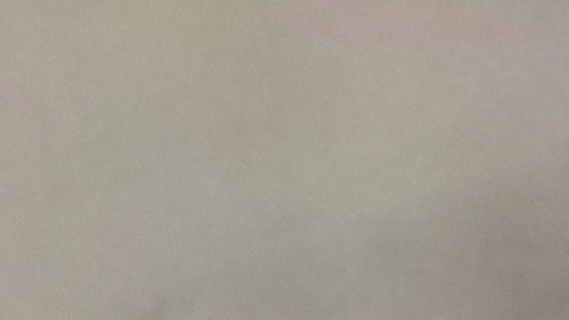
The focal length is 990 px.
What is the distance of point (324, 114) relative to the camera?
0.321 m

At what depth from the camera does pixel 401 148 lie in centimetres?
31.4

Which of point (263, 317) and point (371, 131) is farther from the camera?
point (371, 131)

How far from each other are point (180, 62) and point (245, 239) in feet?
0.223

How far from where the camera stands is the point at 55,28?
1.118 feet

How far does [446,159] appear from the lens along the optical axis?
1.022 ft

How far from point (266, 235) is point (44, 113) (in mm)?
85

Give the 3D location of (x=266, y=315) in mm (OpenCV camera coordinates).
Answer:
(-5, 46, 292)

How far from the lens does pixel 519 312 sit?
0.946 ft

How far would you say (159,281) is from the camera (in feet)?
0.978

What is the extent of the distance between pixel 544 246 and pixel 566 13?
8.5 cm

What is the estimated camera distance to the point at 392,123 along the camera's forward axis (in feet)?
1.043

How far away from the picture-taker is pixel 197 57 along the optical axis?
333mm

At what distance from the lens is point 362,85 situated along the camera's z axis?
0.325 meters

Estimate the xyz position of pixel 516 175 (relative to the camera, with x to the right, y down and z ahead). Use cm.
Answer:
(7.2, 0.5, 30.8)

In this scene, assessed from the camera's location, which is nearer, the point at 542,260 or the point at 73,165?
the point at 542,260

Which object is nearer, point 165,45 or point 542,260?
point 542,260

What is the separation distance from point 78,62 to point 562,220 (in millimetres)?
166

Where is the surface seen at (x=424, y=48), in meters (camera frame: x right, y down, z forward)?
(0.046, -0.037, 0.330)

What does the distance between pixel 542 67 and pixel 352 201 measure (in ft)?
0.259

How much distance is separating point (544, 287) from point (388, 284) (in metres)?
0.046
